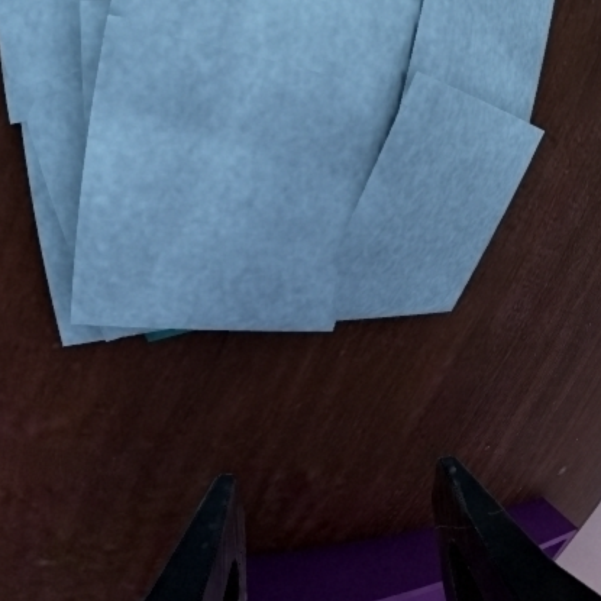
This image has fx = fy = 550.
- Could you tell me how far apart the spot at pixel x=23, y=513 and the spot at pixel x=122, y=118 really are? Answer in a sentence.
- The 3D distance between the spot at pixel x=23, y=513 and the spot at pixel x=122, y=118 comes to 167 mm.
- Range to the spot at pixel x=254, y=58? Answer in a sentence.
- From the viewpoint of this photo, the spot at pixel x=254, y=58 is 124 mm away.
- How far off is the spot at pixel x=526, y=445 from whoever took this picture? Answer in a sentence.
- The range from the camera to the spot at pixel x=526, y=445 is 348 mm.
- Is the spot at pixel x=384, y=400 more than 400 mm from where the picture was taken? True or false?
- False.
- How far from the camera would you say the spot at pixel x=23, y=513 is? Answer in a sentence.
- The spot at pixel x=23, y=513 lies at roughly 196 mm from the camera.
- Say the depth of the spot at pixel x=540, y=377. Answer in a sentence.
- Looking through the camera, the spot at pixel x=540, y=377 is about 314 mm away.
